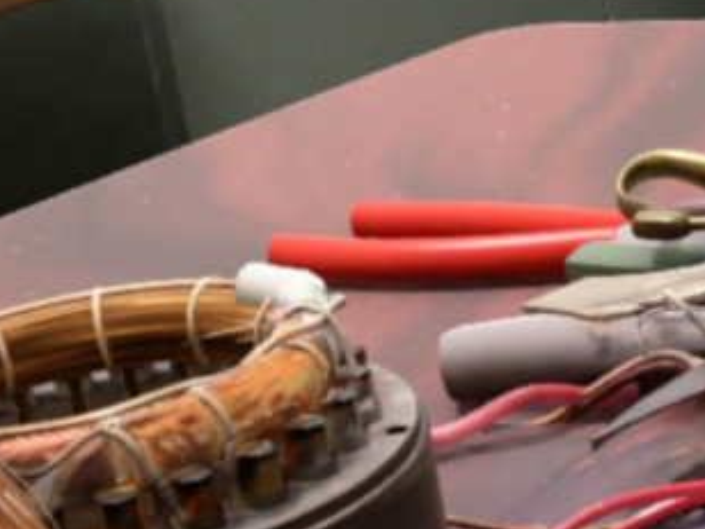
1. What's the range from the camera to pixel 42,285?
71.0 cm
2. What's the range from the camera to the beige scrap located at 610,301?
53.1 cm
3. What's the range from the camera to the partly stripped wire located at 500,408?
51.2 cm
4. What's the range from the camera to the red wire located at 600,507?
40.2 cm
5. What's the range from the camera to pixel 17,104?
169.8 cm
